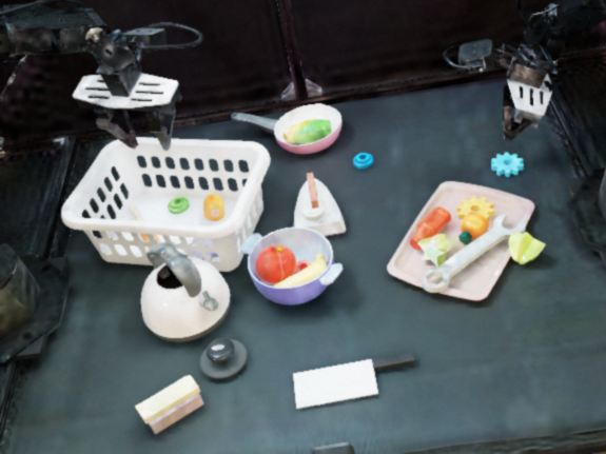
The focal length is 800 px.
1. Which is farther away in this picture, the light blue gear at [506, 159] or the cleaver?
light blue gear
2. Any idea how wide the kettle at [193, 284] is? (in centimeters) Number only.
11.7
3. Can you estimate how far the white basket at [231, 227] is from the kettle at [193, 284]? (in centimeters) Number only.
9.6
4. How far is it from the cleaver at [318, 385] over to the light blue gear at [506, 159]? (in centimeters) Number only.
49.7
